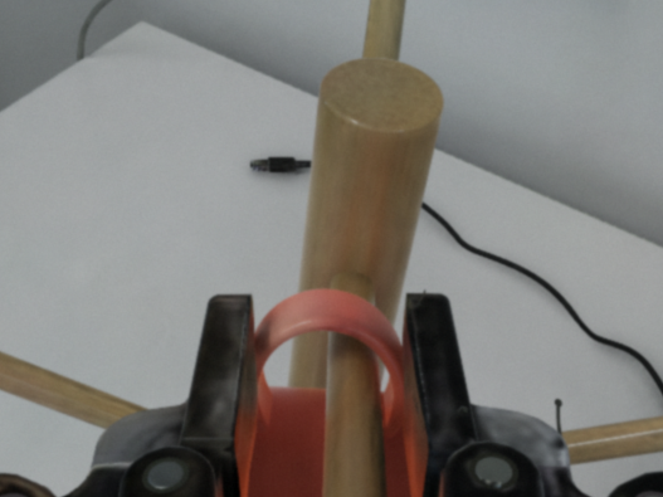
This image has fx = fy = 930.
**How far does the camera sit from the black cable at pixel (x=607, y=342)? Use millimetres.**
591 millimetres

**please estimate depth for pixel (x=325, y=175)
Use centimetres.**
17.2 centimetres

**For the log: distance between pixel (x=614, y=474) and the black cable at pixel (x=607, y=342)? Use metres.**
0.094 metres

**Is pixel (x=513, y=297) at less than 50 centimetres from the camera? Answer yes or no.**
no

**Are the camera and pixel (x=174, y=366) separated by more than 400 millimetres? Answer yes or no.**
yes

